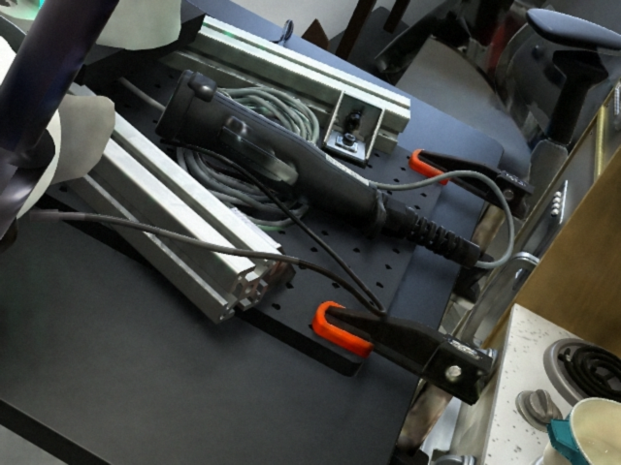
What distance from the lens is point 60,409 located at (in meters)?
0.424

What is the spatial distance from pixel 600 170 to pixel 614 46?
0.347m

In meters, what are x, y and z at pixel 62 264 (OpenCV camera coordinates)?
(-0.143, 0.019, 0.505)

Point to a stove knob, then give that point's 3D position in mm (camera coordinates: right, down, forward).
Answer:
(543, 406), at (238, 177, 890)

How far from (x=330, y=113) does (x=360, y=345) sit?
0.911 ft

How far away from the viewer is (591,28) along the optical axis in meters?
1.277

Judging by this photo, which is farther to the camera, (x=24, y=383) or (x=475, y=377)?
(x=475, y=377)

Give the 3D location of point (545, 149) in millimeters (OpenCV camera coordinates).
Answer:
(380, -134, 1414)

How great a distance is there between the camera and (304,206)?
620mm

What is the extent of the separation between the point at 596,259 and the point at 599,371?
128 mm

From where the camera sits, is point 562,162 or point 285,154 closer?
point 285,154

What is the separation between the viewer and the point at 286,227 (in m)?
0.603

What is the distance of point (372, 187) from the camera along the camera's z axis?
625mm

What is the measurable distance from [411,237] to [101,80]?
244 millimetres

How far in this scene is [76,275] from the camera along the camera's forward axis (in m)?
0.502

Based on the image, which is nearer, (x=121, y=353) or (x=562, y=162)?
(x=121, y=353)

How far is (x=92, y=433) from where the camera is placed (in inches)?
16.53

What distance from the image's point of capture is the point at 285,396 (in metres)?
0.490
